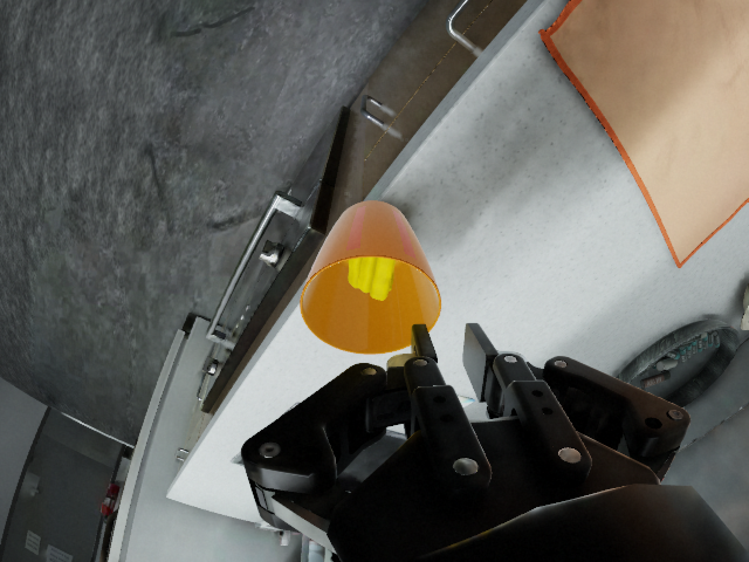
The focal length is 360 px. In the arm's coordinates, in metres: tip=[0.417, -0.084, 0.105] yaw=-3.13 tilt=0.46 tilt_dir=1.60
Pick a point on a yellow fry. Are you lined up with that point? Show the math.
Yellow fry: pixel (364, 282)
Where the gripper would land: (435, 290)
Offset right in the picture ~ -0.040 m
Offset up in the picture ~ -0.023 m (measured parallel to the ground, though from here the point appears above the landing spot)
Picture right, in the arm's axes = (cos(yaw), sin(yaw)) = (cos(-3.13), sin(-3.13)) = (-1.000, -0.012)
Picture up, in the arm's axes = (-sin(yaw), cos(yaw)) = (0.012, -1.000)
Move = offset right * picture right + offset up * picture up = -0.040 * (-1.000, -0.012) + (-0.023) * (0.012, -1.000) = (0.040, 0.023) m
Goal = tip + move = (0.417, -0.084) + (0.040, 0.023) = (0.457, -0.061) m
Length of the move = sqrt(0.040**2 + 0.023**2) = 0.046 m
Lined up (within 0.02 m)? 0.046 >= 0.02, so no
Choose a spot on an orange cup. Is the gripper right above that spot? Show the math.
Orange cup: pixel (352, 330)
Where the gripper would land: (435, 290)
Offset right in the picture ~ -0.048 m
Offset up in the picture ~ -0.042 m
Picture right, in the arm's axes = (cos(yaw), sin(yaw)) = (cos(-3.13), sin(-3.13)) = (-1.000, -0.012)
Picture up, in the arm's axes = (-sin(yaw), cos(yaw)) = (0.012, -1.000)
Move = offset right * picture right + offset up * picture up = -0.048 * (-1.000, -0.012) + (-0.042) * (0.012, -1.000) = (0.047, 0.043) m
Goal = tip + move = (0.417, -0.084) + (0.047, 0.043) = (0.464, -0.041) m
Length of the move = sqrt(0.047**2 + 0.043**2) = 0.064 m
Lined up (within 0.02 m)? 0.064 >= 0.02, so no
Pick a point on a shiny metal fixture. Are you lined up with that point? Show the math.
Shiny metal fixture: pixel (270, 259)
Where the gripper would land: (435, 290)
Offset right in the picture ~ -0.184 m
Offset up in the picture ~ -0.175 m (measured parallel to the ground, though from here the point appears above the landing spot)
Picture right, in the arm's axes = (cos(yaw), sin(yaw)) = (cos(-3.13), sin(-3.13)) = (-1.000, -0.012)
Picture up, in the arm's axes = (-sin(yaw), cos(yaw)) = (0.012, -1.000)
Move = offset right * picture right + offset up * picture up = -0.184 * (-1.000, -0.012) + (-0.175) * (0.012, -1.000) = (0.182, 0.177) m
Goal = tip + move = (0.417, -0.084) + (0.182, 0.177) = (0.599, 0.093) m
Length of the move = sqrt(0.182**2 + 0.177**2) = 0.254 m
Lined up (within 0.02 m)? 0.254 >= 0.02, so no
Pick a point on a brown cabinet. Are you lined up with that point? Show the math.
Brown cabinet: pixel (409, 75)
Where the gripper would land: (435, 290)
Offset right in the picture ~ 0.013 m (measured parallel to the ground, though from here the point appears left of the landing spot)
Offset up in the picture ~ 0.054 m
Picture right, in the arm's axes = (cos(yaw), sin(yaw)) = (cos(-3.13), sin(-3.13)) = (-1.000, -0.012)
Picture up, in the arm's axes = (-sin(yaw), cos(yaw)) = (0.012, -1.000)
Move = offset right * picture right + offset up * picture up = 0.013 * (-1.000, -0.012) + 0.054 * (0.012, -1.000) = (-0.012, -0.054) m
Goal = tip + move = (0.417, -0.084) + (-0.012, -0.054) = (0.405, -0.138) m
Length of the move = sqrt((-0.012)**2 + (-0.054)**2) = 0.055 m
Lined up (within 0.02 m)? 0.055 >= 0.02, so no
